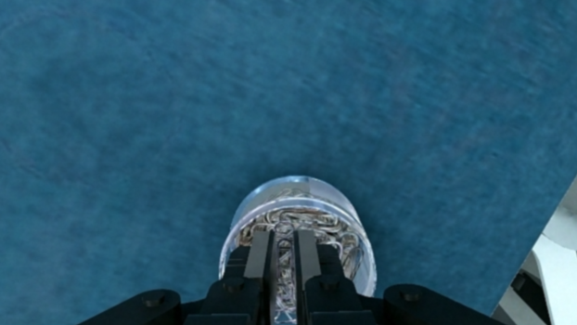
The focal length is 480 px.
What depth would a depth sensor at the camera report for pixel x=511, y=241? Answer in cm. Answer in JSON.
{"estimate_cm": 21.0}
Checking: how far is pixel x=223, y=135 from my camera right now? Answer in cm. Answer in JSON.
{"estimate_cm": 19.9}
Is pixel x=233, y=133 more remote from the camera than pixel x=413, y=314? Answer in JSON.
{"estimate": true}
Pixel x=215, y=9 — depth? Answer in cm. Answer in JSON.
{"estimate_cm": 18.8}
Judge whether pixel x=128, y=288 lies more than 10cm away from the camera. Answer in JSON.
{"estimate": true}
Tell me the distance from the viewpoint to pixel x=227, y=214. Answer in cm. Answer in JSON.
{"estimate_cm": 20.7}
